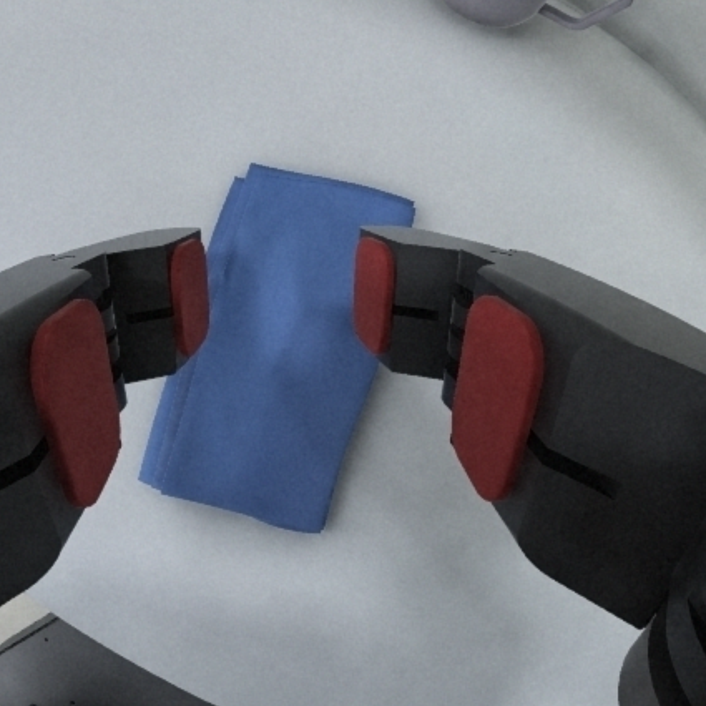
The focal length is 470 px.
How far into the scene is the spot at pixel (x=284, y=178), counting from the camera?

23.5 centimetres.

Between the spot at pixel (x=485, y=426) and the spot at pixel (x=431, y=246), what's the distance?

I'd say 5.9 centimetres.

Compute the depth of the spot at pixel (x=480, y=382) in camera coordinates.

It's 8.4 centimetres away.

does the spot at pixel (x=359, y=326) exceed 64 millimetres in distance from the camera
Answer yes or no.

yes

